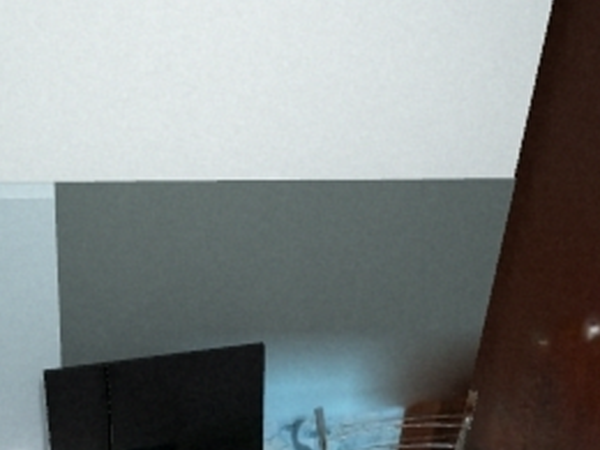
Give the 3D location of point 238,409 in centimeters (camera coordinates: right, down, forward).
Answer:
(-12.4, 37.8, 189.9)

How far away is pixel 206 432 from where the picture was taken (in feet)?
6.200

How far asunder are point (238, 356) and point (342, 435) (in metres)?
0.320

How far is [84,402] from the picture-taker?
1.776 metres

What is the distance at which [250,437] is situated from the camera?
192.9cm

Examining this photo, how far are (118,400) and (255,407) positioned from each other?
286mm

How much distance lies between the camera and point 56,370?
1742 mm

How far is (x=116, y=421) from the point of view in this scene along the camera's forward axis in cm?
181.2

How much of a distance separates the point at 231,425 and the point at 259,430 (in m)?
0.063

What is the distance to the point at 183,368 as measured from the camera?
1.827 metres

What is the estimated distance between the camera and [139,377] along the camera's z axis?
180.0 cm

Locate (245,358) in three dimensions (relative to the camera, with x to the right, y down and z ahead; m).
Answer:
(-0.108, 0.269, 1.869)

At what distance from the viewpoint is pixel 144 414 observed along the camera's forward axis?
182.8cm
